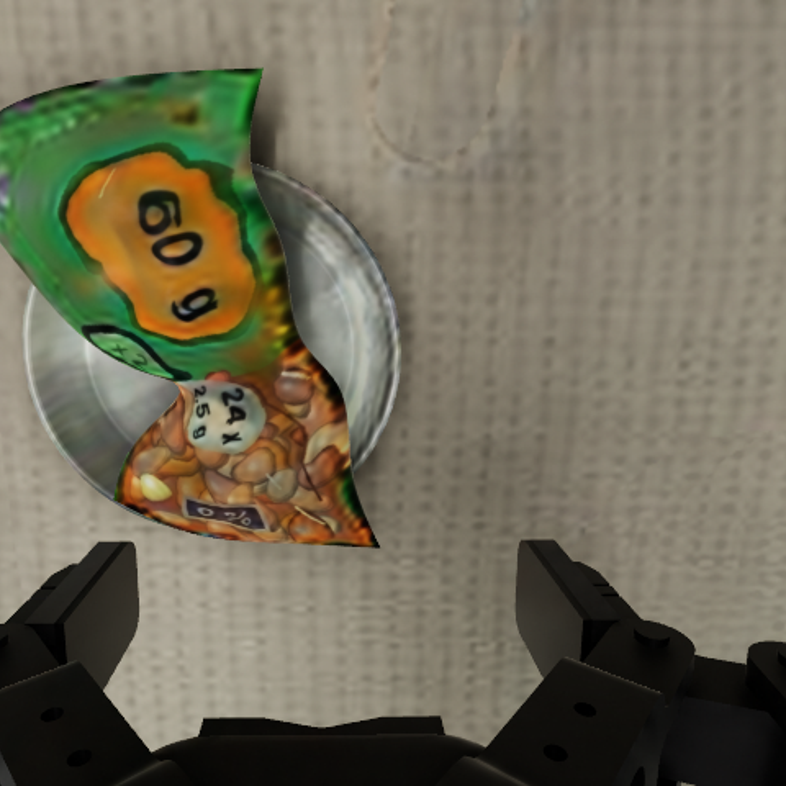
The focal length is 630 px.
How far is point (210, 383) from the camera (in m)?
0.223
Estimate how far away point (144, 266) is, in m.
0.202
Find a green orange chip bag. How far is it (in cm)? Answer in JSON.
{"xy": [172, 182], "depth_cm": 20.1}
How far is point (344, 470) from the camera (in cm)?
23.4
